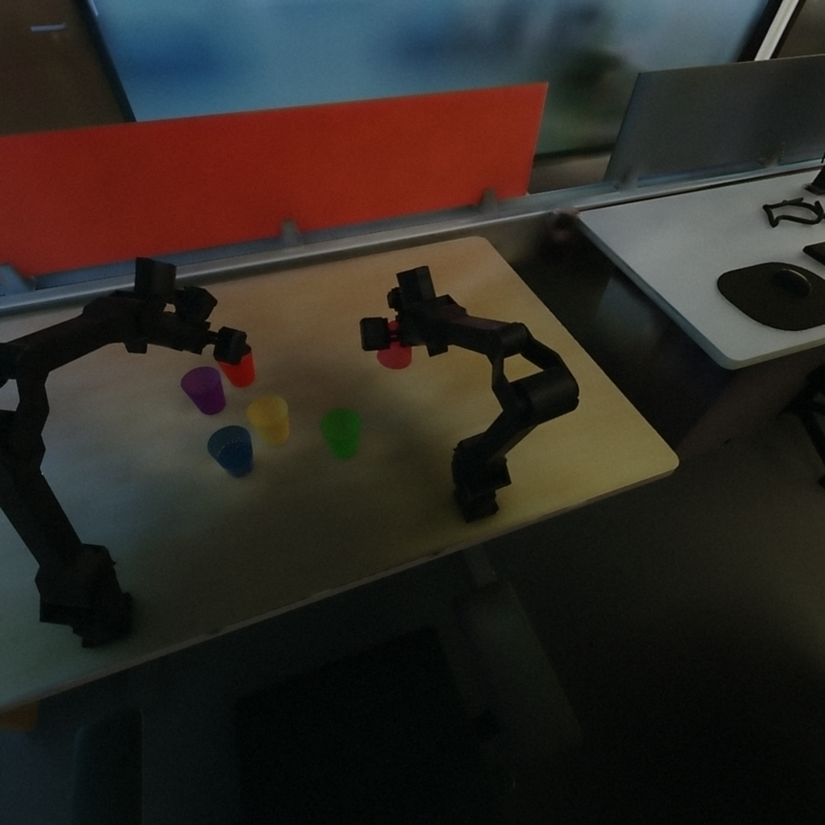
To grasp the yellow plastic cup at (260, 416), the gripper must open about seventy-five millimetres.
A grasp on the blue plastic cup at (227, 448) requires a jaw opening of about ninety-eight millimetres.
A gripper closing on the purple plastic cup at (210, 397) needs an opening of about ninety-nine millimetres.
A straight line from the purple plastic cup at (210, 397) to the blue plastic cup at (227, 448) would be one hundred twenty-four millimetres long.
